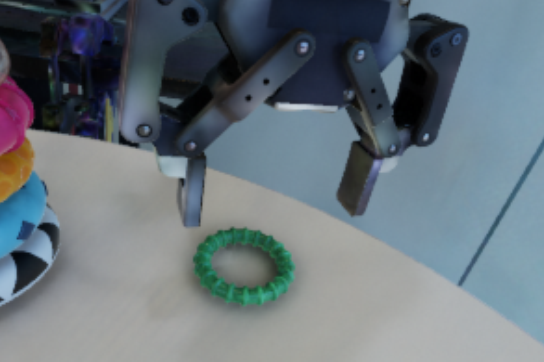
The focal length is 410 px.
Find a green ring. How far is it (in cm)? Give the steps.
Location: (266, 292)
Edge pixels: (194, 266), (294, 266)
Span in the image = 294 - 194 = 100 px
Physical span ≈ 6.1 cm
Depth = focal length × physical span / span in the image = 410 × 6.1 / 100 = 25.0 cm
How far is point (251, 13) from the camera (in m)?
0.145
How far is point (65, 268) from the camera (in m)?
0.232
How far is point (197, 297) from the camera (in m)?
0.232
